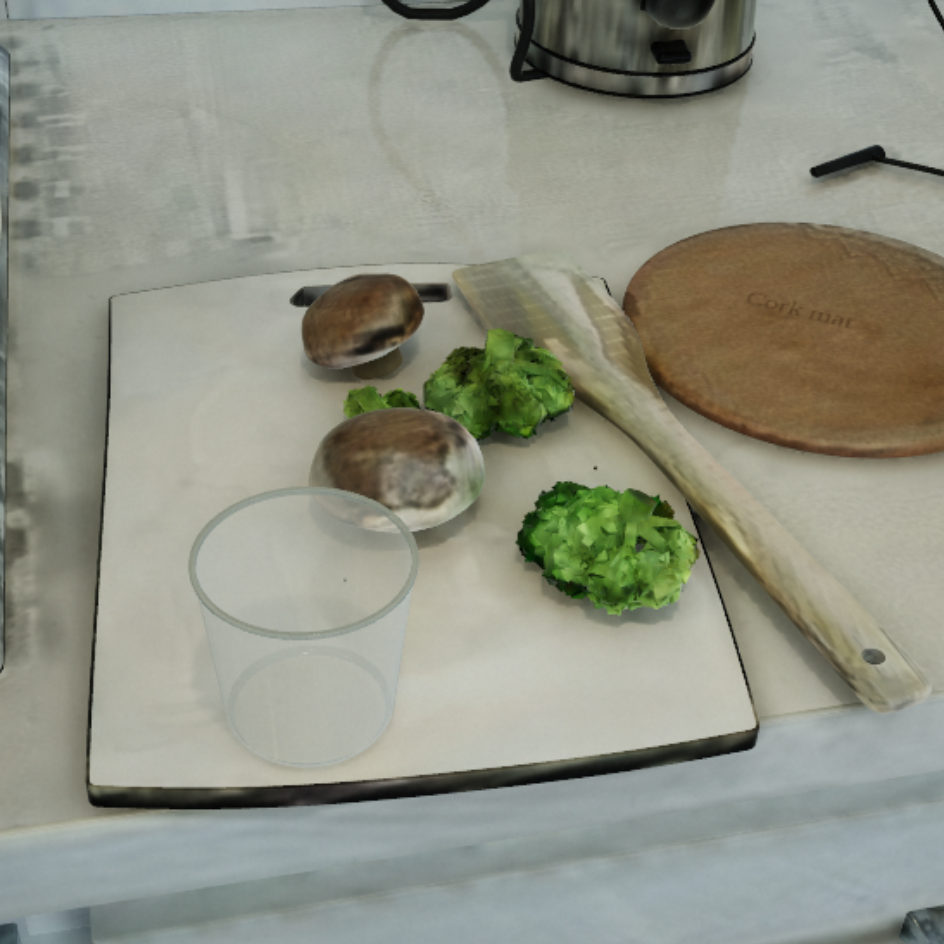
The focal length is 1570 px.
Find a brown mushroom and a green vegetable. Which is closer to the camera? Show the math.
Brown mushroom: pixel (358, 304), depth ≈ 63.3 cm
Green vegetable: pixel (601, 563), depth ≈ 53.8 cm
Compare the depths: 53.8 < 63.3
Closer to the camera: green vegetable
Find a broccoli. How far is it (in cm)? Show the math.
Position in the image: (473, 385)
Opposite edges: (448, 355), (555, 420)
Size in the image = √((555 − 448)² + (420 − 355)²) = 125 px
True size ≈ 5.3 cm
Depth = focal length × true size ÷ size in the image = 1570 × 5.3 ÷ 125 = 66.6 cm
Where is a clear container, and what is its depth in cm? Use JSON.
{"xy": [289, 641], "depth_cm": 44.3}
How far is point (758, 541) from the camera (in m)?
0.576
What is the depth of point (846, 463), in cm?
64.4
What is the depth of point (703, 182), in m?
0.832
